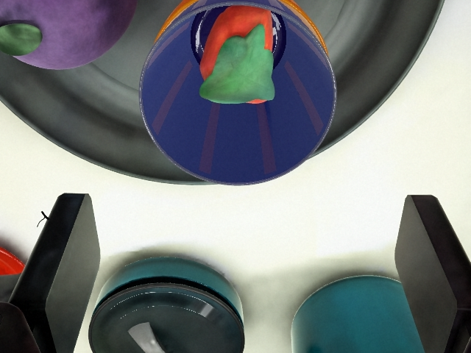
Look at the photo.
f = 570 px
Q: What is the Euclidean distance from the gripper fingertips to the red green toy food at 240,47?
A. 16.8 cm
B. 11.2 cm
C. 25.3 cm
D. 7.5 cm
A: B
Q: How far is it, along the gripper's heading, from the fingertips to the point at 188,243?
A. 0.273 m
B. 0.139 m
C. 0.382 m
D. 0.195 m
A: D
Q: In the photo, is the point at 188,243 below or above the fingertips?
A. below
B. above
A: A
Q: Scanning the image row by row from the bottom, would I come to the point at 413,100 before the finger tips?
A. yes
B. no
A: B
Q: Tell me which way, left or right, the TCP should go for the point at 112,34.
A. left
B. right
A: A
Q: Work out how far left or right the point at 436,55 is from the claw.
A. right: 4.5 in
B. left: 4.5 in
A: A
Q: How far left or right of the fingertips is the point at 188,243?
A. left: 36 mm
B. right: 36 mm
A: A
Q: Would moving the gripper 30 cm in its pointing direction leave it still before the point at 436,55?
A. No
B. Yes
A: A
